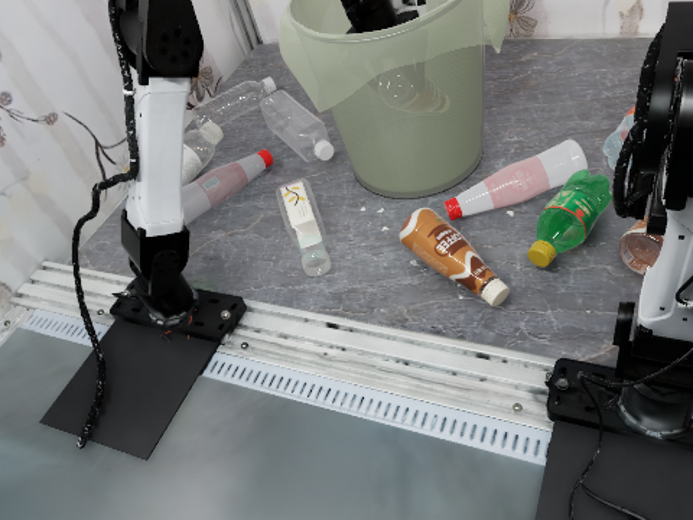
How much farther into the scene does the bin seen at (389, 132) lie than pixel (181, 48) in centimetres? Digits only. 19
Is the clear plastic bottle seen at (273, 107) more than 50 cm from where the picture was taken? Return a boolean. true
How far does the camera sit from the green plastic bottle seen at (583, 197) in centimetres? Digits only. 76
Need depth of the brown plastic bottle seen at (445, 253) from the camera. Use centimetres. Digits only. 77
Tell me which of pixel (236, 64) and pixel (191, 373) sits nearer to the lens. pixel (191, 373)
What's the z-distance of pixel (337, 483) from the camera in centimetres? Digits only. 64
